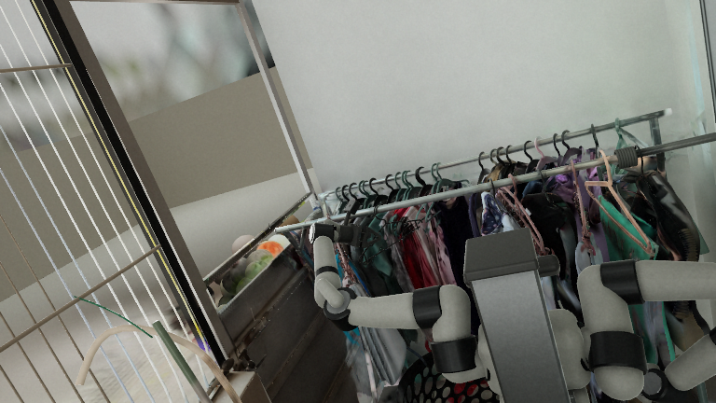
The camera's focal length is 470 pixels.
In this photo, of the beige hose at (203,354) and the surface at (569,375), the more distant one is the beige hose at (203,354).
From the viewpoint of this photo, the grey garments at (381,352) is 1.47 meters away.
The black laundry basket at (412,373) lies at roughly 1.62 meters from the camera.
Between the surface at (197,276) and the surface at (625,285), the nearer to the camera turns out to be the surface at (625,285).
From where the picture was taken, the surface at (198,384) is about 1.05 meters away.
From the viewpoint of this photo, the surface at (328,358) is 2.01 meters away.
